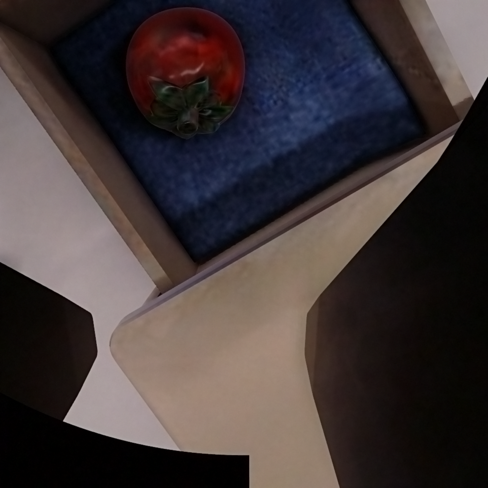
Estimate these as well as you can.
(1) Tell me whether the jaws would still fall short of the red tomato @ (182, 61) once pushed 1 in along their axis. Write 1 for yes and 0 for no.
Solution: 1
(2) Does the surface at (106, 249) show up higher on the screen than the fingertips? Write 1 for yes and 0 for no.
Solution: 1.
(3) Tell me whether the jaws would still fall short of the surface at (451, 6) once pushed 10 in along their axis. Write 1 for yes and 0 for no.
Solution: 0
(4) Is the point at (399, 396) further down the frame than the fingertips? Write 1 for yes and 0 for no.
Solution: 1.
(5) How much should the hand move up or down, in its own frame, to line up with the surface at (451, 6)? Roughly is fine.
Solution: The up/down move of the end effector in its own frame that lines it up with the surface at (451, 6) is 8 cm up.
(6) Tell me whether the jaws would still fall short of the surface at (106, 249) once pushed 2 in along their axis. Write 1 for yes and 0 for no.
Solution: 1
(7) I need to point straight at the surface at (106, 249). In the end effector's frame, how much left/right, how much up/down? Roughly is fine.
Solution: Go 6 cm to the left and 3 cm down.
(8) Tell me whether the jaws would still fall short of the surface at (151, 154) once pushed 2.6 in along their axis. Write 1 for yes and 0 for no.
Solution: 1
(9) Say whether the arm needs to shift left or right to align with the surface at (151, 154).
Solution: My answer: left.
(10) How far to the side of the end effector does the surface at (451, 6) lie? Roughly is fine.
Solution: Best guess: 11 cm to the right.
